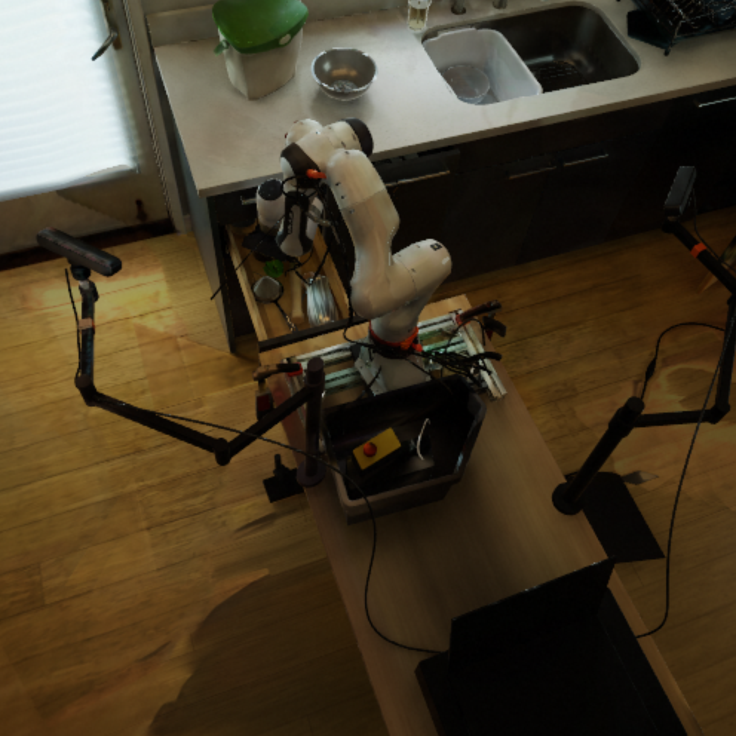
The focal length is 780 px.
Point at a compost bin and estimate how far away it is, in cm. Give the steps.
Pixel: (251, 48)
Opposite edges: (225, 59), (307, 9)
Size in the image = sqrt((307 - 225)^2 + (59 - 9)^2) = 96 px
True size: about 27.6 cm
Depth = focal length * true size / size in the image = 780 * 27.6 / 96 = 224.2 cm
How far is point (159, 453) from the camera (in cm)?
265.7
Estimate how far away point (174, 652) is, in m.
2.312
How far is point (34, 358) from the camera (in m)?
2.830
